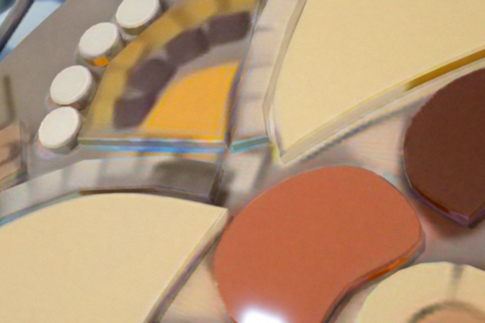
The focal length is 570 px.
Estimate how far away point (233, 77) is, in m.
0.146
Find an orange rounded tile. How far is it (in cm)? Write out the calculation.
Pixel: (284, 311)
Edge pixels: (254, 198), (352, 290)
Size in pixels = sqrt((352 - 254)^2 + (290 - 198)^2) = 134 px
Actual size: about 3.0 cm
Distance from the camera = focal length * actual size / size in pixels = 570 * 3.0 / 134 = 12.8 cm
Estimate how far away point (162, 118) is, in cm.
14.9
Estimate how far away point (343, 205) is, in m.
0.121
